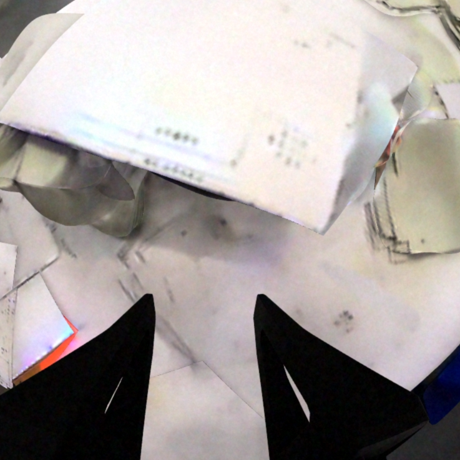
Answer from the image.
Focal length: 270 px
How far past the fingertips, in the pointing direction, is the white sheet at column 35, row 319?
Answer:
102mm
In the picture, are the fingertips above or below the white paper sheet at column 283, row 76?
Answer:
below
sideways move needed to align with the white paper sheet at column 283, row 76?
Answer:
right 47mm
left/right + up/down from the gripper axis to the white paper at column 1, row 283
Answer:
left 263mm; down 113mm
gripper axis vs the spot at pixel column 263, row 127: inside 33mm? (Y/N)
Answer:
N
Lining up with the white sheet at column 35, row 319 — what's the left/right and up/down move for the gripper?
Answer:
left 202mm; down 142mm
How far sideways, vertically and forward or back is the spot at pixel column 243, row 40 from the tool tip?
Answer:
right 24mm; up 118mm; forward 94mm
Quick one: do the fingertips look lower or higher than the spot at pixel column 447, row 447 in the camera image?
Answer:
higher
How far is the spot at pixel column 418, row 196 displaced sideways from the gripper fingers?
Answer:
right 231mm
